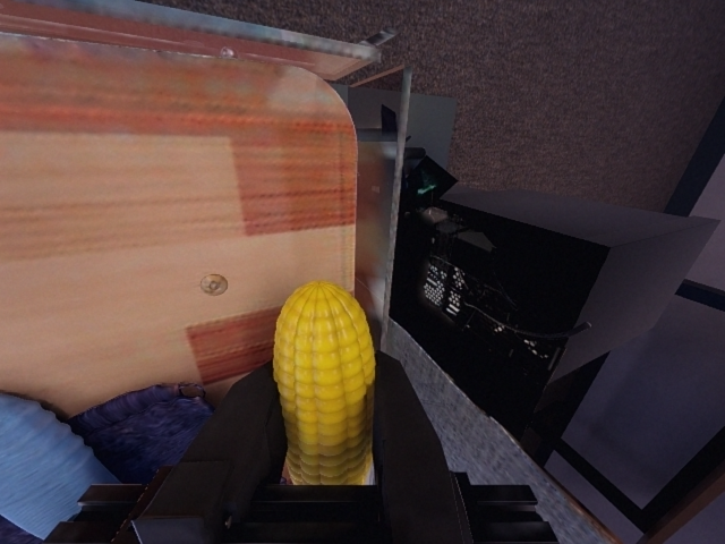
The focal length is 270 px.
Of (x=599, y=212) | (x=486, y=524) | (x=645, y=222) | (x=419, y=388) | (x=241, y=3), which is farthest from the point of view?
(x=241, y=3)

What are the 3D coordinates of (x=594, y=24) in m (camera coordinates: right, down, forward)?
(0.664, -0.710, 0.761)

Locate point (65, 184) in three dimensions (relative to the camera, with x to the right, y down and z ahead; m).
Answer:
(-0.073, -0.022, 0.065)

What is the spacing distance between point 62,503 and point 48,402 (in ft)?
0.098

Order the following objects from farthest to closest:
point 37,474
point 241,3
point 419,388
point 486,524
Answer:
point 241,3 → point 419,388 → point 37,474 → point 486,524

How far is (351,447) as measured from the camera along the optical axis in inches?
3.15

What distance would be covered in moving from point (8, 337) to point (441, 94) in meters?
0.788

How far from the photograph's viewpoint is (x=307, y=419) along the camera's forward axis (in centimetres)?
7.1

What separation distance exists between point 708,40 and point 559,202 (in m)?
1.513

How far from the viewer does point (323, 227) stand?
0.326ft

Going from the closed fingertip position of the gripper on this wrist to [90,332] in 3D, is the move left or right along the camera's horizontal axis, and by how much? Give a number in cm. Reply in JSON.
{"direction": "left", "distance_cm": 7.1}

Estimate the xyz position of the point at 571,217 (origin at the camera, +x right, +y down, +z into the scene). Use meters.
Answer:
(0.215, -0.057, 0.273)

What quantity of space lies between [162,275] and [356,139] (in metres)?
0.077

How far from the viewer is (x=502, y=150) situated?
80.6 cm

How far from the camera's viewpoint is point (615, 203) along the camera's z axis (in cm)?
123.5

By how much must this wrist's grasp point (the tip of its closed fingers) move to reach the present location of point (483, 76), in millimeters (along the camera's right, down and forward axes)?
(320, -536, 582)

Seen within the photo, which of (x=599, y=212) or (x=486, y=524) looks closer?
(x=486, y=524)

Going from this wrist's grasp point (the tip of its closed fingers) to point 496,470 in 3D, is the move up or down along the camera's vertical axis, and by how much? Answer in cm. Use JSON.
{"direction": "down", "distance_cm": 4.5}

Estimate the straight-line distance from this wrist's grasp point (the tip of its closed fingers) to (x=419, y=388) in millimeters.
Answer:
74

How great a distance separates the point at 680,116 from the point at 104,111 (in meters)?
1.937

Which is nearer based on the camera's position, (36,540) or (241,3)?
(36,540)

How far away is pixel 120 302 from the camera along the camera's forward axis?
8.1cm

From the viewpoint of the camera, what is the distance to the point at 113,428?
0.296 ft

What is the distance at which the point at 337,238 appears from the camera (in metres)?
0.104

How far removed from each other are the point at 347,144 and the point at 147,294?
0.081 meters

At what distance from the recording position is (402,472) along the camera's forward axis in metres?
0.053

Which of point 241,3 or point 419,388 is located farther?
point 241,3
